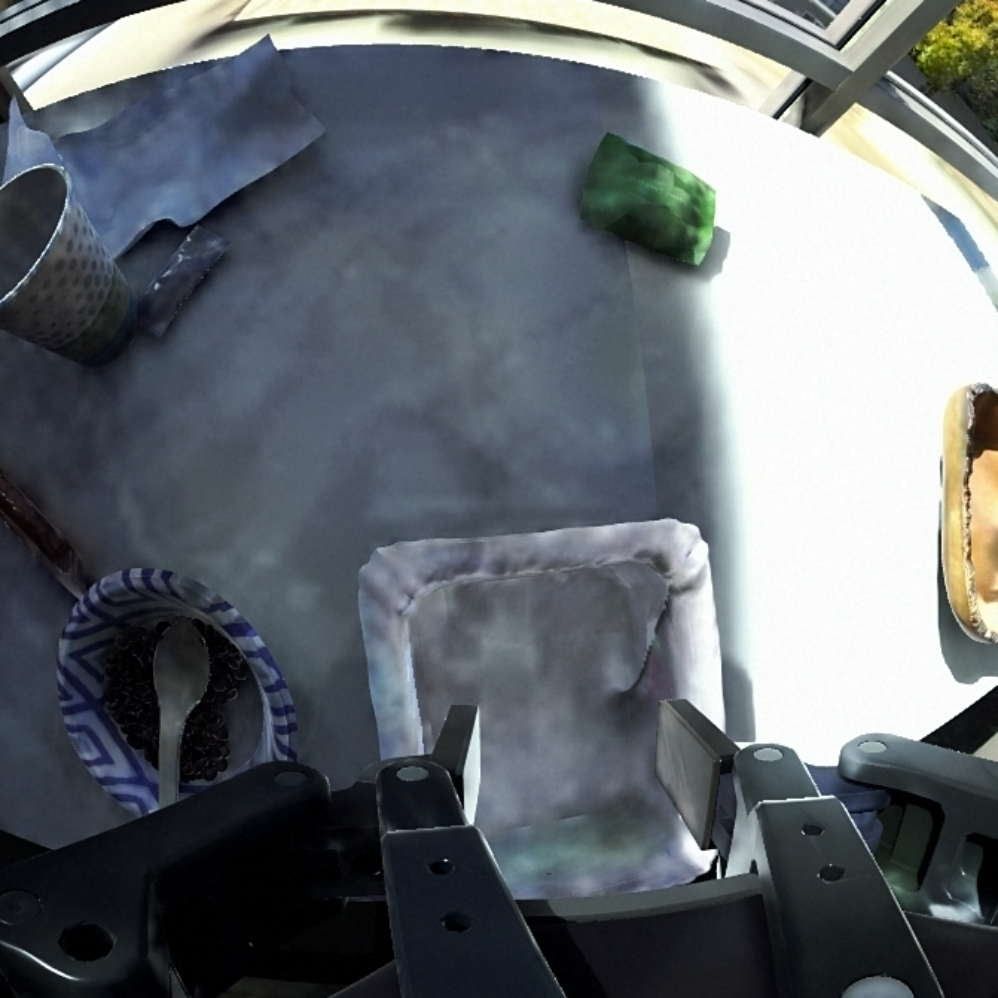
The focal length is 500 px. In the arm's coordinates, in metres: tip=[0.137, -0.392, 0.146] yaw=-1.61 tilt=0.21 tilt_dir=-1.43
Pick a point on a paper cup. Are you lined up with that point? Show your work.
Paper cup: pixel (51, 277)
Going straight down, the gripper lands at: (488, 642)
Gap right in the picture ≈ -0.221 m
Gap up in the picture ≈ 0.159 m
Picture right, in the arm's axes = (cos(yaw), sin(yaw)) = (cos(-1.61), sin(-1.61)) = (-0.039, -0.999)
Picture up, in the arm's axes = (-sin(yaw), cos(yaw)) = (0.999, -0.039)
Move = gap right * picture right + gap up * picture up = -0.221 * (-0.039, -0.999) + 0.159 * (0.999, -0.039) = (0.167, 0.215) m
Goal = tip + move = (0.137, -0.392) + (0.167, 0.215) = (0.304, -0.177) m
Distance to move = sqrt(0.167^2 + 0.215^2) = 0.272 m
Lined up (within 0.02 m)? 0.272 >= 0.02, so no
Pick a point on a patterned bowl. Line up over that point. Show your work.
Patterned bowl: pixel (137, 781)
Going straight down, the gripper lands at: (488, 642)
Gap right in the picture ≈ -0.202 m
Gap up in the picture ≈ -0.096 m
Picture right, in the arm's axes = (cos(yaw), sin(yaw)) = (cos(-1.61), sin(-1.61)) = (-0.039, -0.999)
Picture up, in the arm's axes = (-sin(yaw), cos(yaw)) = (0.999, -0.039)
Move = gap right * picture right + gap up * picture up = -0.202 * (-0.039, -0.999) + (-0.096) * (0.999, -0.039) = (-0.088, 0.206) m
Goal = tip + move = (0.137, -0.392) + (-0.088, 0.206) = (0.049, -0.186) m
Distance to move = sqrt((-0.088)^2 + 0.206^2) = 0.224 m
Already lined up (within 0.02 m)? 0.224 >= 0.02, so no
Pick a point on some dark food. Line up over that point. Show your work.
Dark food: pixel (137, 641)
Going straight down, the gripper lands at: (488, 642)
Gap right in the picture ≈ -0.201 m
Gap up in the picture ≈ -0.014 m
Picture right, in the arm's axes = (cos(yaw), sin(yaw)) = (cos(-1.61), sin(-1.61)) = (-0.039, -0.999)
Picture up, in the arm's axes = (-sin(yaw), cos(yaw)) = (0.999, -0.039)
Move = gap right * picture right + gap up * picture up = -0.201 * (-0.039, -0.999) + (-0.014) * (0.999, -0.039) = (-0.006, 0.201) m
Goal = tip + move = (0.137, -0.392) + (-0.006, 0.201) = (0.131, -0.191) m
Distance to move = sqrt((-0.006)^2 + 0.201^2) = 0.201 m
Already lined up (within 0.02 m)? 0.201 >= 0.02, so no
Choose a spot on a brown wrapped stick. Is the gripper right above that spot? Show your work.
Brown wrapped stick: pixel (18, 519)
Going straight down, the gripper lands at: (488, 642)
Gap right in the picture ≈ -0.297 m
Gap up in the picture ≈ 0.048 m
Picture right, in the arm's axes = (cos(yaw), sin(yaw)) = (cos(-1.61), sin(-1.61)) = (-0.039, -0.999)
Picture up, in the arm's axes = (-sin(yaw), cos(yaw)) = (0.999, -0.039)
Move = gap right * picture right + gap up * picture up = -0.297 * (-0.039, -0.999) + 0.048 * (0.999, -0.039) = (0.060, 0.295) m
Goal = tip + move = (0.137, -0.392) + (0.060, 0.295) = (0.197, -0.097) m
Distance to move = sqrt(0.060^2 + 0.295^2) = 0.301 m
Lined up (within 0.02 m)? 0.301 >= 0.02, so no
